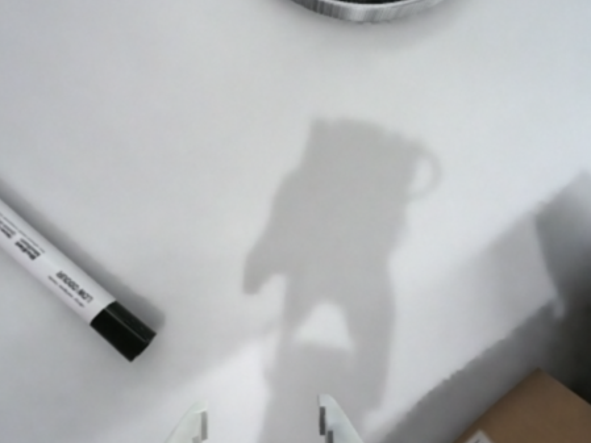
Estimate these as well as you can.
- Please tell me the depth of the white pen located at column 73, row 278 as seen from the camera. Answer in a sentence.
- That's 14.8 cm.
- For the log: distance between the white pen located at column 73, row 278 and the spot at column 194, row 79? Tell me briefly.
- Straight line: 13.2 cm.
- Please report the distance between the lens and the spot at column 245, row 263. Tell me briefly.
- Roughly 16.0 cm from the viewpoint.
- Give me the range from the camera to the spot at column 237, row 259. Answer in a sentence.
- Its depth is about 16.0 cm.
